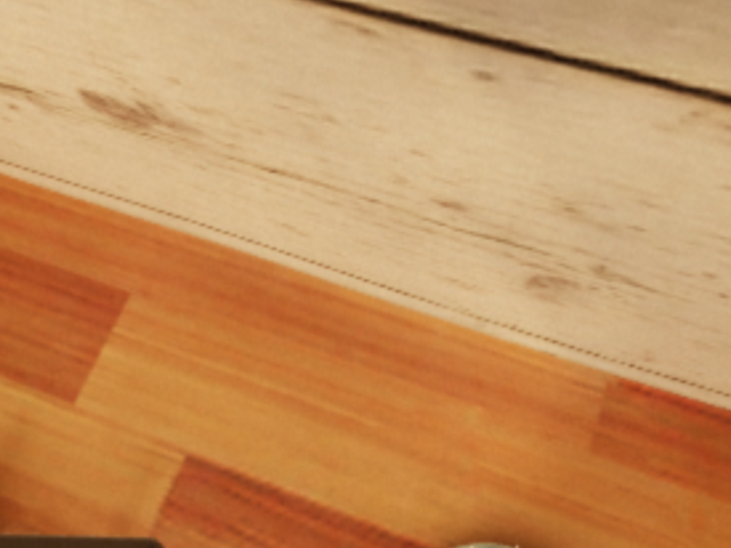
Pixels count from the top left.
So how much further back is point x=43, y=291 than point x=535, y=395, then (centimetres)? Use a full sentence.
Measured from the camera, point x=43, y=291 sits behind point x=535, y=395 by 2.7 cm.
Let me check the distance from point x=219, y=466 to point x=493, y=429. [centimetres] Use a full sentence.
Point x=219, y=466 and point x=493, y=429 sit about 6.2 cm from each other.
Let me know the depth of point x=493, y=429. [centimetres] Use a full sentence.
Point x=493, y=429 appears at a camera distance of 17.2 cm.
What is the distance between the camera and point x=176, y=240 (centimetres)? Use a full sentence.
The depth of point x=176, y=240 is 19.9 cm.
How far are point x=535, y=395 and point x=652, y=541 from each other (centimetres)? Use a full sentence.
The segment joining point x=535, y=395 and point x=652, y=541 has a length of 3.8 cm.
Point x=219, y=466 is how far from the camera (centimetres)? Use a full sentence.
The estimated depth of point x=219, y=466 from the camera is 18.0 cm.
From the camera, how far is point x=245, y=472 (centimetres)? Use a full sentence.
The estimated depth of point x=245, y=472 from the camera is 17.9 cm.
